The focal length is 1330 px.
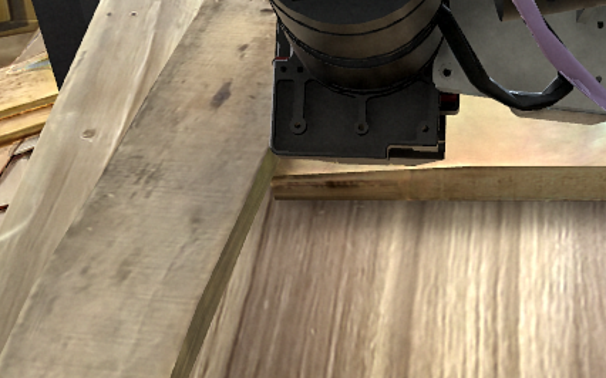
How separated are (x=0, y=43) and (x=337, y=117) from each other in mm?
1658

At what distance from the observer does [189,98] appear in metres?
0.714

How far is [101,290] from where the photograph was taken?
58.6cm

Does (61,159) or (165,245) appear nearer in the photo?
(165,245)

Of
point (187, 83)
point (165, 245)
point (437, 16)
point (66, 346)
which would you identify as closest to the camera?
point (437, 16)

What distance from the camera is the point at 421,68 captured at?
18.23 inches

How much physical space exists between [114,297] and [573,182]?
280mm

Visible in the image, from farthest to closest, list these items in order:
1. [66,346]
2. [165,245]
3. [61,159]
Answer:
[61,159] > [165,245] > [66,346]

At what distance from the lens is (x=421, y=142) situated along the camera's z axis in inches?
18.45

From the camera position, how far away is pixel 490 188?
2.428 ft

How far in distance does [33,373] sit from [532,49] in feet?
0.801

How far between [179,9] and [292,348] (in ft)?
1.029

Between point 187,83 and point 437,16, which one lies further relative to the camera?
point 187,83

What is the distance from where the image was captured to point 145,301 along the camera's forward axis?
57.9 centimetres

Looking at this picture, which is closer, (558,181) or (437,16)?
(437,16)

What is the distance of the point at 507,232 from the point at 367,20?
37.2 cm

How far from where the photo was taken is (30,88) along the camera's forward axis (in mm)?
1952

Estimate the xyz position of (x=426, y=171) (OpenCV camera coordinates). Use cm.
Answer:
(6.8, -1.0, 73.8)

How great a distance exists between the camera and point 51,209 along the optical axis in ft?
2.548

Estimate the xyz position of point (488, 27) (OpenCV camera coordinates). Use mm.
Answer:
(65, -56, 467)

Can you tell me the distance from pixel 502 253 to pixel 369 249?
0.238 feet

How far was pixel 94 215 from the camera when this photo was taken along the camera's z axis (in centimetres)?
63.3

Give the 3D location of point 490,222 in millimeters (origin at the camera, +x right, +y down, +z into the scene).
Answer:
(103, 18, 733)
